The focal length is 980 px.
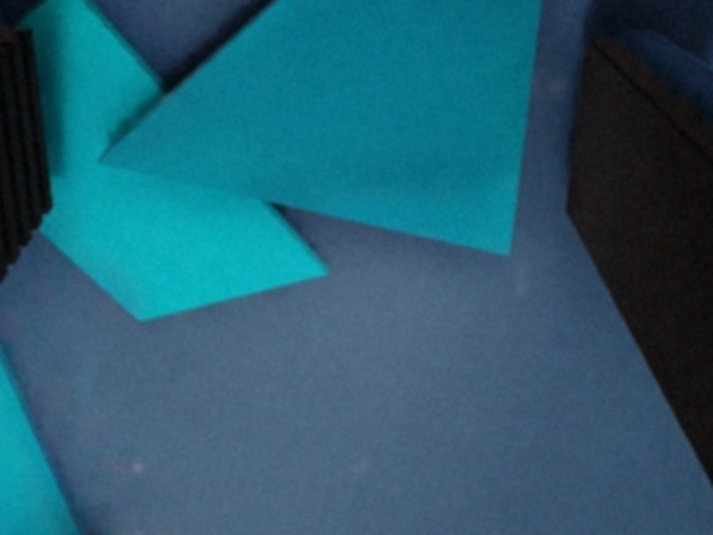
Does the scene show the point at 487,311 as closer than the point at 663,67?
No

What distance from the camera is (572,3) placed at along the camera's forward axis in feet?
0.35

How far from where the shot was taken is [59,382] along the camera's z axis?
0.422 feet

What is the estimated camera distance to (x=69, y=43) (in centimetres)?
10.7

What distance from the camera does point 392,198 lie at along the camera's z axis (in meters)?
0.11

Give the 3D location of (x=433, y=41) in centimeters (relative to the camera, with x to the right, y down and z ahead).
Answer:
(0.8, -2.4, 10.3)

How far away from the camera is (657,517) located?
136mm

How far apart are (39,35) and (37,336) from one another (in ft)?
0.13

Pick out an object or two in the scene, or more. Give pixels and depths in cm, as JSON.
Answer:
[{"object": "teal paper triangle", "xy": [447, 65], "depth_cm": 10.5}]

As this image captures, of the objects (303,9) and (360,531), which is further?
(360,531)

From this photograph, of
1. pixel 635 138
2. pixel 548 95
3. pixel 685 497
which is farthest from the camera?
pixel 685 497

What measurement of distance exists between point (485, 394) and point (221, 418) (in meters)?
0.04

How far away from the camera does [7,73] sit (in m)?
0.09

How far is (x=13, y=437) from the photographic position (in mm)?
131

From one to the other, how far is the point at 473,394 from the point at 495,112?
3.9 cm

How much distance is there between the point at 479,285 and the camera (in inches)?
4.76

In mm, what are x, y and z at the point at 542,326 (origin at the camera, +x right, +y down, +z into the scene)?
(23, 7, 123)

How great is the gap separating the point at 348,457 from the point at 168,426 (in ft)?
0.08
